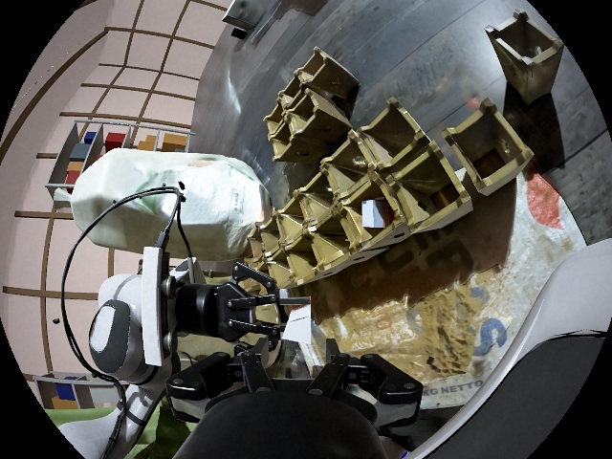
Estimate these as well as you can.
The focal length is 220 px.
In this picture, how far from the camera is the spot at (x=107, y=163)? Reply in plain English.
Answer:
The camera is 425 mm from the spot at (x=107, y=163).
How big is the depth gap between the spot at (x=469, y=272) and the spot at (x=476, y=117)? Reply in plain English.
Answer:
It's 105 mm deeper.
How far back from the lens is the tan container at (x=427, y=192)? Reply in plain English.
Answer:
It's about 346 mm away.
How far into the scene is the spot at (x=155, y=387), counting from the camera? Reply in plain English.
Answer:
Somewhere near 230 mm.
Hey, which is nearer the camera, the spot at (x=330, y=235) or the spot at (x=252, y=406)? Reply in plain English.
Answer:
That would be the spot at (x=252, y=406).
Calculate the distance from the spot at (x=401, y=267) to the tan container at (x=427, y=192). Reply in plain English.
Answer:
The distance is about 158 mm.
